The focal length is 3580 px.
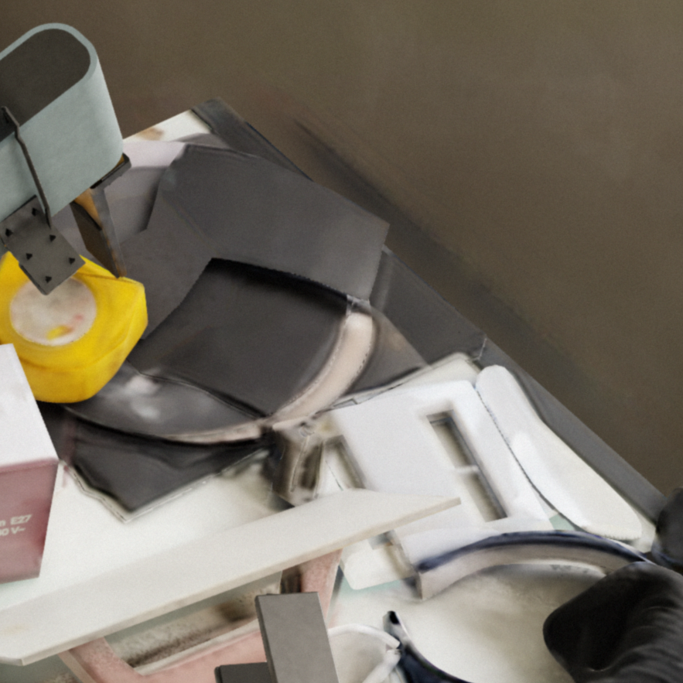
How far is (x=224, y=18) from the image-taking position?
2.947 meters

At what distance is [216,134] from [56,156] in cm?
34.0

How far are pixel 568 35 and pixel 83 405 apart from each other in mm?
745

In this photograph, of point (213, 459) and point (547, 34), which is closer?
point (213, 459)

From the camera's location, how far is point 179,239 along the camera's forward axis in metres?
2.105

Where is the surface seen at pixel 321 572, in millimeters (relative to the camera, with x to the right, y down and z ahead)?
(-11, 123, 1912)

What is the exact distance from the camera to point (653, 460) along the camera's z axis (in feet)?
9.141

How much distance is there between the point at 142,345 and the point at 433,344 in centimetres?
17.7

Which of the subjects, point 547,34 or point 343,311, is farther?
point 547,34

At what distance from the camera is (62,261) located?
1892 millimetres

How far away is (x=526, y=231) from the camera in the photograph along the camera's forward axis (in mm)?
2779

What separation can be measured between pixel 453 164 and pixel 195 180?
0.694 metres

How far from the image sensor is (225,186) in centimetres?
213.6

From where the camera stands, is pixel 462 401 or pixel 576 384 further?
pixel 576 384

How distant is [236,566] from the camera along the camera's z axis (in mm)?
1871

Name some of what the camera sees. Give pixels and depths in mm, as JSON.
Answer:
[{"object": "white board", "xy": [73, 630], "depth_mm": 1817}, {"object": "sandpaper sheet", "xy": [291, 206], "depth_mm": 2128}]

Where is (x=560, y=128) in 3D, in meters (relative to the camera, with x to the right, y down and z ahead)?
(0.165, -0.161, 2.696)

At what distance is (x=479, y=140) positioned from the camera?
9.093 ft
